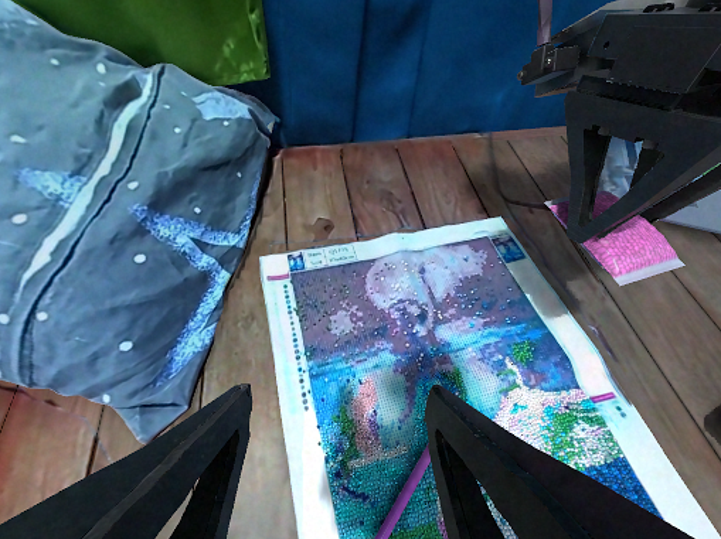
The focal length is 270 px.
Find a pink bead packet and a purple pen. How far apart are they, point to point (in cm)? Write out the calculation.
Pink bead packet: at (640, 248), depth ≈ 15.7 cm
Purple pen: at (418, 474), depth ≈ 20.1 cm
Gap in the image plane ≈ 19.9 cm
Depth gap = 20.1 − 15.7 = 4.4 cm
Total distance = √(gap in the image plane² + depth gap²) = √(19.9² + 4.4²) = 20.4 cm
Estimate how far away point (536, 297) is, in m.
0.273
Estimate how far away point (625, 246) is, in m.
0.159
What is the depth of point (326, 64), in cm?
31.1
